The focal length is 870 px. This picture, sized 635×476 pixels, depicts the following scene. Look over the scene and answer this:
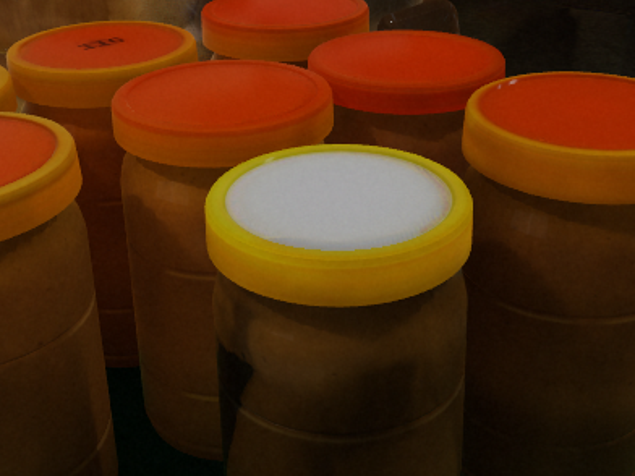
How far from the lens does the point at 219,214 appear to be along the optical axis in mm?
216

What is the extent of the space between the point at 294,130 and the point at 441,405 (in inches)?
3.88

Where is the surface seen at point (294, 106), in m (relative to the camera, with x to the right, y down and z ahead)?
(-0.008, -0.043, 0.284)

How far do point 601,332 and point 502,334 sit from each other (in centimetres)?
3.0

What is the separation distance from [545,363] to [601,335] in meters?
0.019

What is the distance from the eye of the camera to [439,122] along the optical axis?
0.315m

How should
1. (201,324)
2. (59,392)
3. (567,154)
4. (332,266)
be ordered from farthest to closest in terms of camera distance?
(201,324) > (59,392) > (567,154) > (332,266)

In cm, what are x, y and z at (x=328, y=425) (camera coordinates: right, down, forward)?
(0.3, 4.7, 21.7)

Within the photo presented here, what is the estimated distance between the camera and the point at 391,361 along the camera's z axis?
211 mm

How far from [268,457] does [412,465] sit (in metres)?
0.038

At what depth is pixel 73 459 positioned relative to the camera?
277mm

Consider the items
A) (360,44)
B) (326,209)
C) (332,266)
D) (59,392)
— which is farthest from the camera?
(360,44)

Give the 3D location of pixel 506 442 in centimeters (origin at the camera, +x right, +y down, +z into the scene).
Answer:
(6.3, 6.8, 29.1)

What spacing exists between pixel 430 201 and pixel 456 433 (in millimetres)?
67

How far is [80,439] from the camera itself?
27.7cm

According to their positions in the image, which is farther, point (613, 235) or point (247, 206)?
point (613, 235)

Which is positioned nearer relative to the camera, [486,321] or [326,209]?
[326,209]

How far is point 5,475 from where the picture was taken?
262 millimetres

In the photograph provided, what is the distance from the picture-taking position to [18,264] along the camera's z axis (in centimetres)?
23.9

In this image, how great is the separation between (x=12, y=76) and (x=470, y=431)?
0.704ft

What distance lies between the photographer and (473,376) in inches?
11.48

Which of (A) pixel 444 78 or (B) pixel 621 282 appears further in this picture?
(A) pixel 444 78

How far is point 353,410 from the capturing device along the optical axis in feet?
0.704
